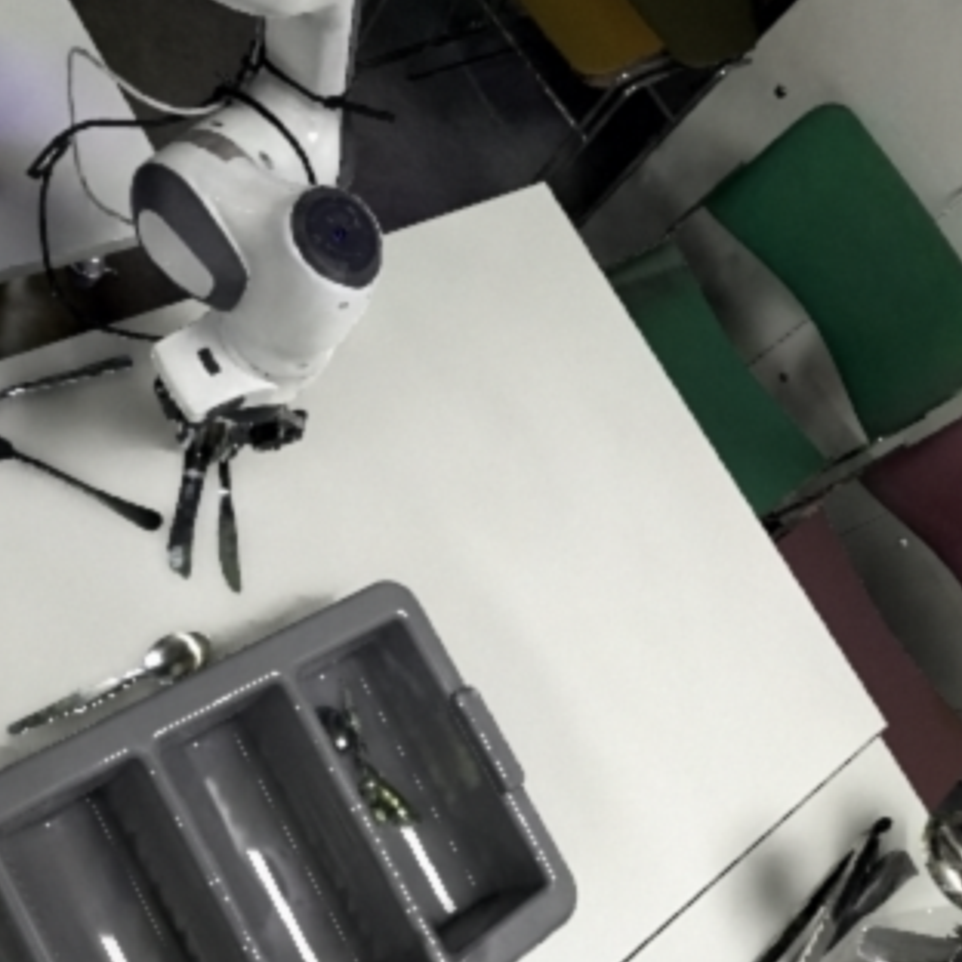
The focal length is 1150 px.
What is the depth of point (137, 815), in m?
0.890
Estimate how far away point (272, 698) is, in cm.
93.2
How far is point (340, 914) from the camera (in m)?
0.952
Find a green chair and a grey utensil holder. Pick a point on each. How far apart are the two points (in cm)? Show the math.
Green chair: pixel (871, 294), depth ≈ 174.7 cm
Grey utensil holder: pixel (229, 932), depth ≈ 83.4 cm
Gap in the image plane ≈ 101.7 cm
Depth gap = 174.7 - 83.4 = 91.3 cm
Straight-line distance = sqrt(gap in the image plane^2 + depth gap^2) = sqrt(101.7^2 + 91.3^2) = 136.7 cm
